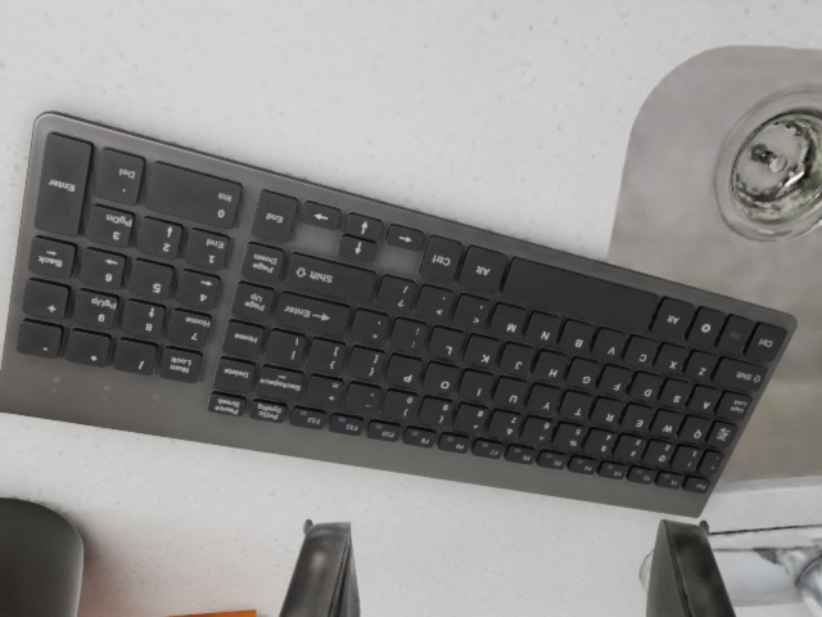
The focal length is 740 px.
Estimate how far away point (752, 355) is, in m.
0.396
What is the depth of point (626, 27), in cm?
31.1
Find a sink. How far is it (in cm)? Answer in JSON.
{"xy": [804, 144], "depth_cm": 55.8}
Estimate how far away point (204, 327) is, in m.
0.322
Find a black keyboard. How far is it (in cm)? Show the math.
Pixel: (460, 391)
Edge pixels: (15, 259), (773, 375)
Span in the image = sqrt((773 - 15)^2 + (375 - 259)^2) = 767 px
True span ≈ 36.1 cm
Depth = focal length * true span / span in the image = 740 * 36.1 / 767 = 34.8 cm
